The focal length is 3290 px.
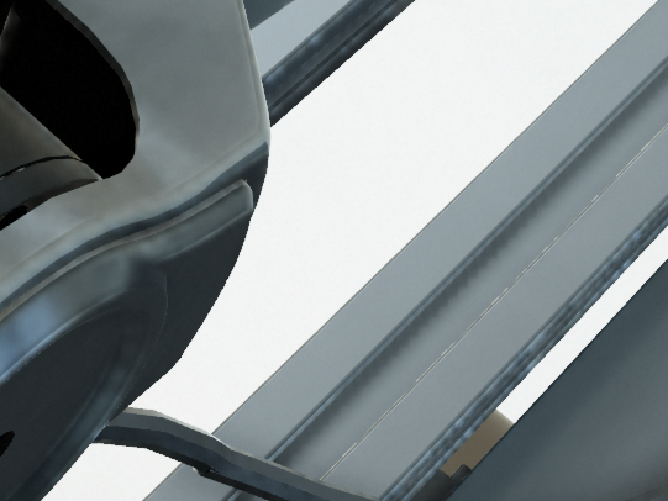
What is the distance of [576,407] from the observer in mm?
634

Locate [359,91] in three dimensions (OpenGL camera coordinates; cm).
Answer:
(1.3, 8.1, -168.1)

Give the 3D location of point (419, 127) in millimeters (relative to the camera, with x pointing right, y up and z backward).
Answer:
(44, 63, -1679)

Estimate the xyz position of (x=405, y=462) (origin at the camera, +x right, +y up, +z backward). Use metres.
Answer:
(0.013, -0.038, -0.582)

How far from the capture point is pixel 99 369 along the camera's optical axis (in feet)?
1.188

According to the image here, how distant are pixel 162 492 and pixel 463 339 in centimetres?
7.2

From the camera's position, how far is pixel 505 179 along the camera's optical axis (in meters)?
0.631

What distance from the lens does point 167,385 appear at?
1528 millimetres

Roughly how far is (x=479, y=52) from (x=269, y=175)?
0.161 metres

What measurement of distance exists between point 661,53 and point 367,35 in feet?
0.199

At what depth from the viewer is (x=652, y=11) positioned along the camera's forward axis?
2.207ft

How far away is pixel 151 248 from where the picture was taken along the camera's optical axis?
1.141 ft

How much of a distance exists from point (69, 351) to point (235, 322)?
1216 mm

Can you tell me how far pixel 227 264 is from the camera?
1.226 ft

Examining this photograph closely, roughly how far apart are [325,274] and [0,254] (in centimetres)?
127.2

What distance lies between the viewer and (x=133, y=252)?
344 millimetres

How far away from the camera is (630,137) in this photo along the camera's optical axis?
656 mm
